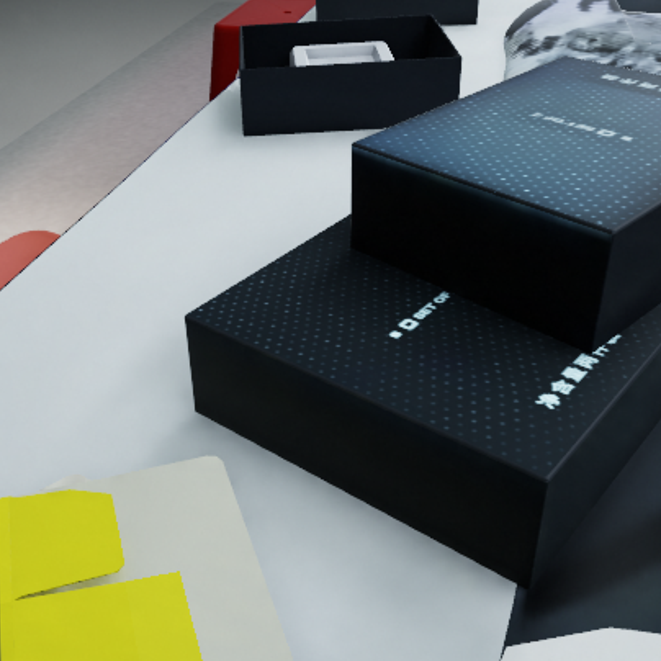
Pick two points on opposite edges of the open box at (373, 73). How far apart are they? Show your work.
Real size ≈ 16.8 cm
Opposite edges: (238, 81), (461, 68)
Size in the image = √((461 − 238)² + (81 − 68)²) = 223 px
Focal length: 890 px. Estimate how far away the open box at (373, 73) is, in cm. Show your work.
Depth = focal length × real size ÷ size in the image = 890 × 16.8 ÷ 223 = 67.0 cm
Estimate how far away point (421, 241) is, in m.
0.390
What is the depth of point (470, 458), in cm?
30.8
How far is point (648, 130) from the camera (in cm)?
39.1
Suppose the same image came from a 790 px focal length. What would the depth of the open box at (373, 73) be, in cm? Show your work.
Depth = focal length × real size ÷ size in the image = 790 × 16.8 ÷ 223 = 59.5 cm
